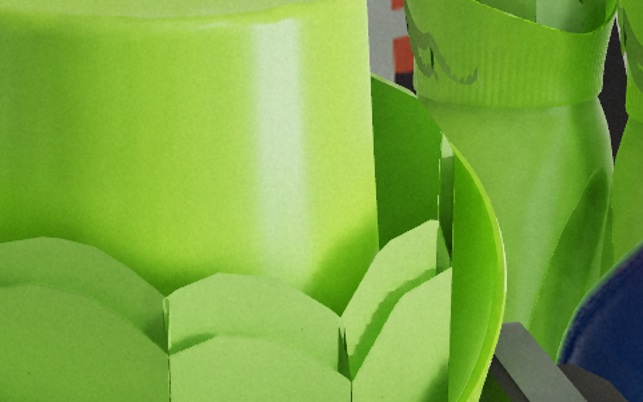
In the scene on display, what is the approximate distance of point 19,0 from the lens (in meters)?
0.115

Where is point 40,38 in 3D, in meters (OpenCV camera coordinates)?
(-0.022, -0.013, 0.109)

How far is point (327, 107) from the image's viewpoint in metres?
0.116

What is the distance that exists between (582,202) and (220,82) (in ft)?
1.075

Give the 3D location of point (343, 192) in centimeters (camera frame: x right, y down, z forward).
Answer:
(0.2, -0.1, 12.0)

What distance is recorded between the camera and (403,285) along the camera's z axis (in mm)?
122

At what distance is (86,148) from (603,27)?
0.319 metres

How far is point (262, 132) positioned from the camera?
0.112 metres

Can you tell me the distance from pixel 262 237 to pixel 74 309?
0.054 ft

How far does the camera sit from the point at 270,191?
114 mm

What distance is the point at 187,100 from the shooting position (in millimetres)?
109

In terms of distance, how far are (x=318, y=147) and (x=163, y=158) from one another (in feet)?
0.044

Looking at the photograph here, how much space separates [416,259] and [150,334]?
0.085 ft

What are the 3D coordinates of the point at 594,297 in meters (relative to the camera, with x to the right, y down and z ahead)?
(0.056, 0.020, 0.303)

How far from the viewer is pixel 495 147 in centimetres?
40.6

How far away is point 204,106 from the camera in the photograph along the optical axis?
0.110m

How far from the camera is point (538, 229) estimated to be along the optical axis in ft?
1.327
